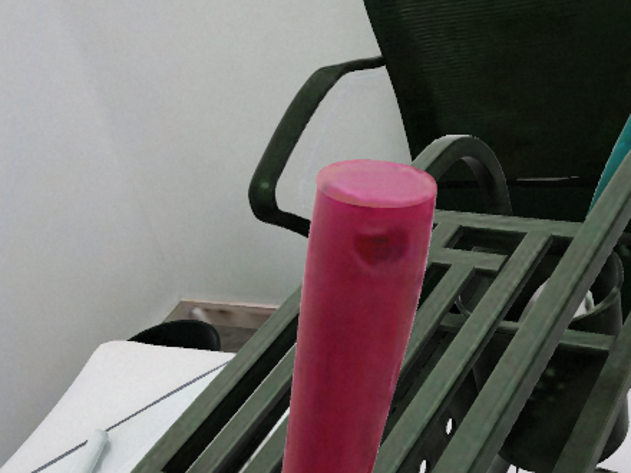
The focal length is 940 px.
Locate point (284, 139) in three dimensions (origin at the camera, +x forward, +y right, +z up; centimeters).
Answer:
(122.4, -4.0, 12.6)

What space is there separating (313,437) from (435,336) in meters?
0.215

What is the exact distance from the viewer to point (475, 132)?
1.347 metres

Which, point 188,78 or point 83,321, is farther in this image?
point 83,321

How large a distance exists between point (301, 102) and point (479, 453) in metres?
1.052

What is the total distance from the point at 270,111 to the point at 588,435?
1422 mm

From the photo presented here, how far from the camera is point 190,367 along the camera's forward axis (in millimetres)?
769

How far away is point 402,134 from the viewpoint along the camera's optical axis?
1604 mm

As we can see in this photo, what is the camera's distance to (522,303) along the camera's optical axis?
0.457 meters

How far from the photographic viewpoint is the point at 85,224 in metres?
1.873

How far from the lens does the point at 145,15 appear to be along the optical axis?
5.633 feet

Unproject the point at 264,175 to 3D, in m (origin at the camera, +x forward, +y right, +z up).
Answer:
(1.188, -0.064, 0.077)

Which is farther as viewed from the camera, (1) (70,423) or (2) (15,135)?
(2) (15,135)

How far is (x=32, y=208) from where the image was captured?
5.758 ft

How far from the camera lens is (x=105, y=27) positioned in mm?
1780

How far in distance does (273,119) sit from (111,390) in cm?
101.0

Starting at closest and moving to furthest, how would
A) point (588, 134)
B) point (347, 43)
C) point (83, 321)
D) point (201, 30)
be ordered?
point (588, 134) → point (347, 43) → point (201, 30) → point (83, 321)
